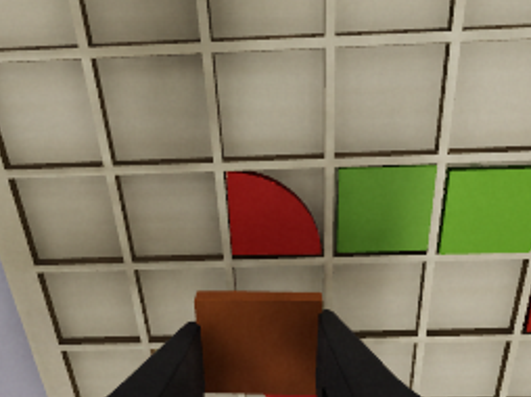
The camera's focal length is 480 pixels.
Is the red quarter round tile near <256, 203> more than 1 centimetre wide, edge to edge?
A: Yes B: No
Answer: A
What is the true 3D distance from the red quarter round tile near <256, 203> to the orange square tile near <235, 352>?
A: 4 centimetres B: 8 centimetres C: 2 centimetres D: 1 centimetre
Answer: A
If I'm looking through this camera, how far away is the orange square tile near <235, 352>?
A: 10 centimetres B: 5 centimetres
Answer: A
